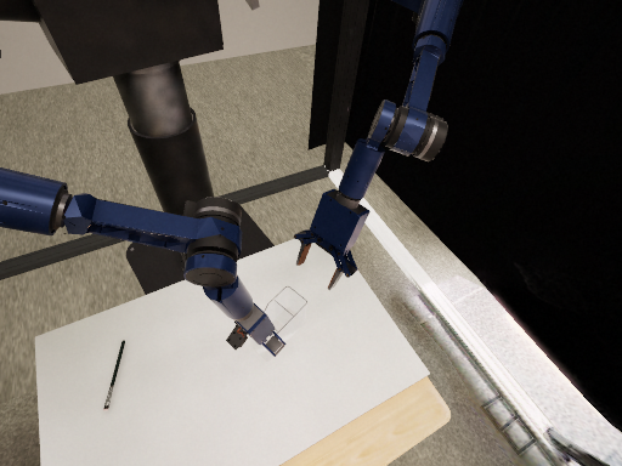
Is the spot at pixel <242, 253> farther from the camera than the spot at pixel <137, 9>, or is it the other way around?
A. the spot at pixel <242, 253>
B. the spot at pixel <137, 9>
A
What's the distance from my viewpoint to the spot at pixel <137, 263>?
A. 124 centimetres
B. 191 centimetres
A
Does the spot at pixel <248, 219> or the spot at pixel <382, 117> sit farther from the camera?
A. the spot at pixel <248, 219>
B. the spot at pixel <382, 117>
A
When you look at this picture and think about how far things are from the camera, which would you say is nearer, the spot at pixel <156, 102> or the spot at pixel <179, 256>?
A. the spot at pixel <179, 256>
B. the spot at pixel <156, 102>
B
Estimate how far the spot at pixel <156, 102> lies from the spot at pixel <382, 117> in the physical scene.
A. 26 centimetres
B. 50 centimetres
B
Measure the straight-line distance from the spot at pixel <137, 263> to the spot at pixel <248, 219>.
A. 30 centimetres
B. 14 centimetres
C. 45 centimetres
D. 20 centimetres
C
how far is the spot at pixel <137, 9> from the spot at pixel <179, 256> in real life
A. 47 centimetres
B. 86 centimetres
B
